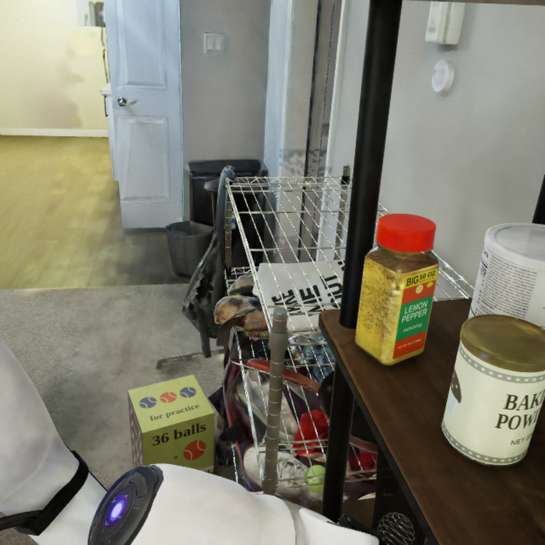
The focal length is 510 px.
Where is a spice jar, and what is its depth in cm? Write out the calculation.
Pixel: (397, 278)
Opposite edges: (359, 299), (431, 308)
Size in the image = √((431 - 359)² + (308 - 299)²) = 73 px
Actual size ≈ 7.3 cm
Depth = focal length · actual size / size in the image = 510 · 7.3 / 73 = 51.0 cm
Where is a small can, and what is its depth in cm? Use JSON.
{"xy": [505, 411], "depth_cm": 38.0}
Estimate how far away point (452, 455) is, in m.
0.414
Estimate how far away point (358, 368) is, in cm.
51.8
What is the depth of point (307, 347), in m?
1.684
